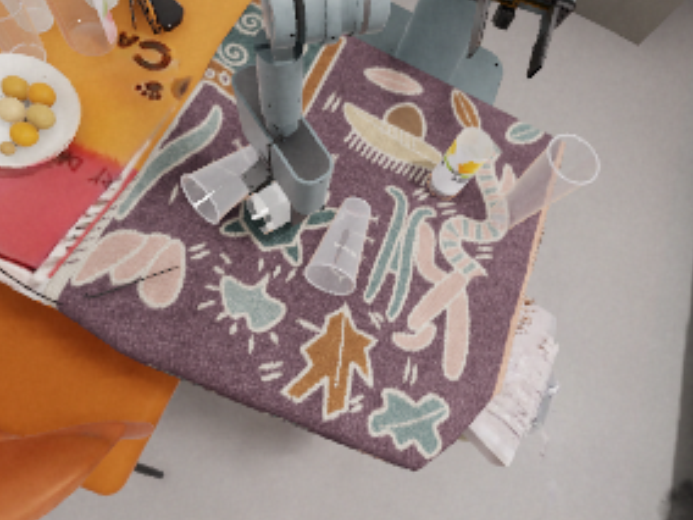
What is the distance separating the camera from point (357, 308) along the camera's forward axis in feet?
2.024

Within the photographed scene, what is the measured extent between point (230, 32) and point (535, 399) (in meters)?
1.001

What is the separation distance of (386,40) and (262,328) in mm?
1116

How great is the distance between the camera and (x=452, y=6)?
3.380ft

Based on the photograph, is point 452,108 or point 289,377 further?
point 452,108

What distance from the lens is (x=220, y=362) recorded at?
0.536 m

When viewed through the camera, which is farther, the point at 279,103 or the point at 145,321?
the point at 145,321

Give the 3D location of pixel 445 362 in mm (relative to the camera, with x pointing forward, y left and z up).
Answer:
(616, -153, -166)

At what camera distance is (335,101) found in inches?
30.01

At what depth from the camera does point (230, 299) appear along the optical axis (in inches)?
22.60

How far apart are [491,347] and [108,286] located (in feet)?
1.939

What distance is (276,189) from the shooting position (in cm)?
60.1

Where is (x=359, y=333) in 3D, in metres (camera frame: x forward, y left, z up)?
(0.602, -0.018, -0.117)

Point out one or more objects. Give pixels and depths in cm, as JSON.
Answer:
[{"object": "frosted clear cup", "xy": [347, 238], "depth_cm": 58.8}]

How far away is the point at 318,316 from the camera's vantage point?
23.52 inches

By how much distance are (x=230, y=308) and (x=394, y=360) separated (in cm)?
25.9

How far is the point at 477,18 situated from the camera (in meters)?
0.634

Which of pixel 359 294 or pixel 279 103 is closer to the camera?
pixel 279 103
